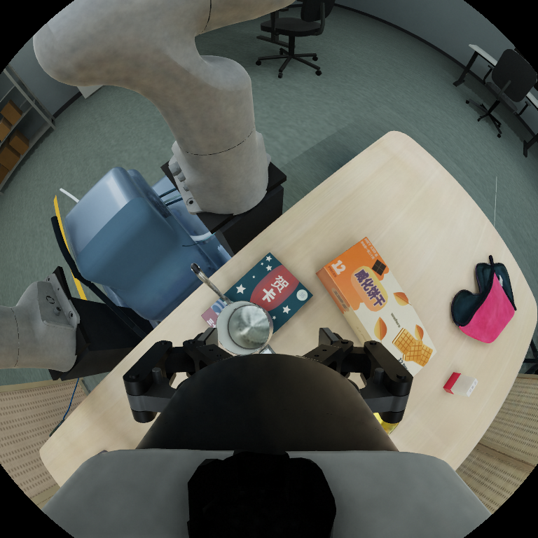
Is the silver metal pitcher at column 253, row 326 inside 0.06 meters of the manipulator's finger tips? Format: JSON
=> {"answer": false}
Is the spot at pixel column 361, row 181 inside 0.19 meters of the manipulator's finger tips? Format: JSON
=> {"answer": false}
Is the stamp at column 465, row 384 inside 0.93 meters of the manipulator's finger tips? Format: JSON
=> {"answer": true}
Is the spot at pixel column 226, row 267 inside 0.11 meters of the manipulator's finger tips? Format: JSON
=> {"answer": false}
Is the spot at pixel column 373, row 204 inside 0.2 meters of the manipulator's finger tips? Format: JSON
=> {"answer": false}
